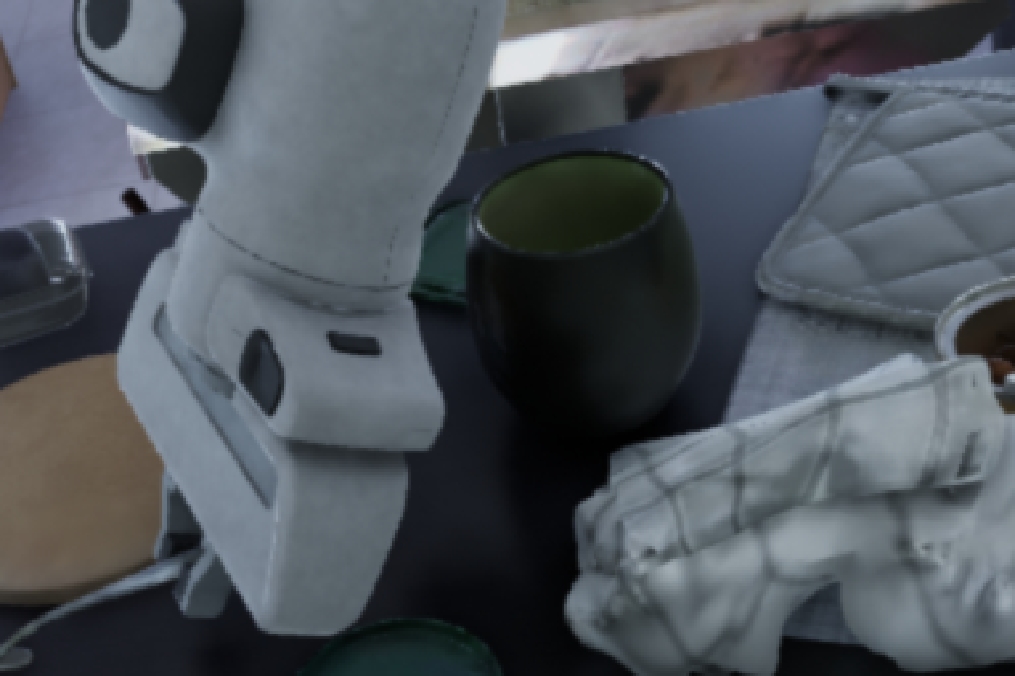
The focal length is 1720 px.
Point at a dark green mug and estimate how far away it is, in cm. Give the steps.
Pixel: (541, 239)
Edge pixels: (584, 148), (584, 437)
Size in the image = 437 - 148 = 289 px
Real size ≈ 13.1 cm
Distance from the camera = focal length × real size / size in the image = 1720 × 13.1 / 289 = 78.0 cm
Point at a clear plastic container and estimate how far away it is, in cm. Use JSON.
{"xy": [27, 306], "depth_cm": 94.7}
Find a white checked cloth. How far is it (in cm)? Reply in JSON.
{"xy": [905, 462], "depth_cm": 62.9}
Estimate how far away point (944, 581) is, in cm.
61.9
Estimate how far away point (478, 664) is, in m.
0.694
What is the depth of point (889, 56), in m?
1.161
